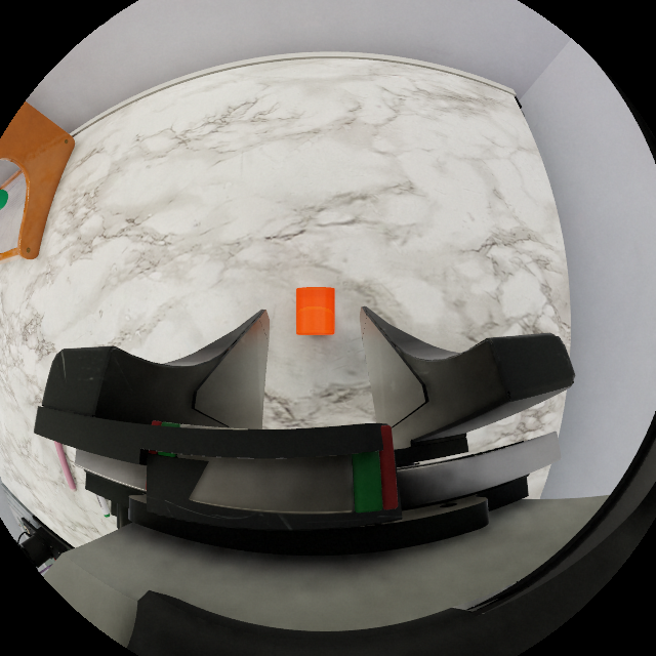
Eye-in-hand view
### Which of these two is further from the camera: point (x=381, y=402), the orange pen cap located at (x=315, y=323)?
the orange pen cap located at (x=315, y=323)

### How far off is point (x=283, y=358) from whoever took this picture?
181mm

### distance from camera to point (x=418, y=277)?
181mm

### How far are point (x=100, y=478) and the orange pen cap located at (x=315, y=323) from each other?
144mm

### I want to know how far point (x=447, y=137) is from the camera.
181mm

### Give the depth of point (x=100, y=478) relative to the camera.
29mm

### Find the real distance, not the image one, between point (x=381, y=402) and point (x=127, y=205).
276mm

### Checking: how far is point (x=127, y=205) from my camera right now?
182mm

